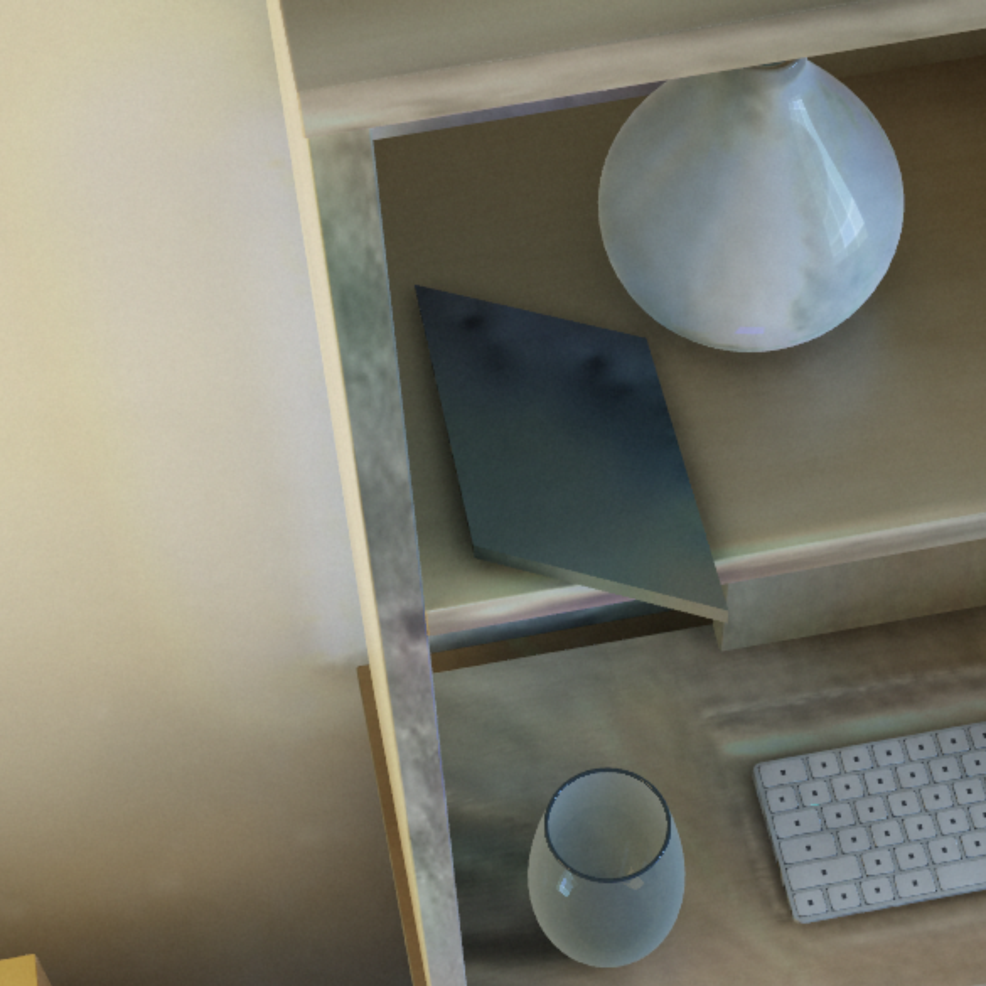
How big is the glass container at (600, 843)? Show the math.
Actual span ~ 10.8 cm
Opposite edges: (605, 767), (605, 967)
Apparent span = 967 - 767 = 200 px
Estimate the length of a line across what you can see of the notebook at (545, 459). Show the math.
Actual span ~ 8.4 cm
Opposite edges: (457, 479), (673, 431)
Apparent span = sqrt((673 - 457)**2 + (479 - 431)**2) = 221 px
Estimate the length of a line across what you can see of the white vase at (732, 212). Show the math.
Actual span ~ 11.0 cm
Opposite edges: (602, 234), (901, 185)
Apparent span = sqrt((901 - 602)**2 + (234 - 185)**2) = 303 px
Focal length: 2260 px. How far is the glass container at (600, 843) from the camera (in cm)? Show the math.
Distance from the camera = focal length * actual span / apparent span = 2260 * 10.8 / 200 = 122.0 cm
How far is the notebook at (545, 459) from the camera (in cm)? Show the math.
Distance from the camera = focal length * actual span / apparent span = 2260 * 8.4 / 221 = 85.9 cm
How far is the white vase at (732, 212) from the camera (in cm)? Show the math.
Distance from the camera = focal length * actual span / apparent span = 2260 * 11.0 / 303 = 82.0 cm
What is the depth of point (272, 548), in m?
1.250
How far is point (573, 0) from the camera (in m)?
0.600
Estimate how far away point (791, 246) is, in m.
0.804
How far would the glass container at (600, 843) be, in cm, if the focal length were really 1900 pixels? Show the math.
Distance from the camera = focal length * actual span / apparent span = 1900 * 10.8 / 200 = 102.6 cm
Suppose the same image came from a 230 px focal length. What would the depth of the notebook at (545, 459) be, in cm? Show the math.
Distance from the camera = focal length * actual span / apparent span = 230 * 8.4 / 221 = 8.7 cm
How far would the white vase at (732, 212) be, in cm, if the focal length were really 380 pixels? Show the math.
Distance from the camera = focal length * actual span / apparent span = 380 * 11.0 / 303 = 13.8 cm
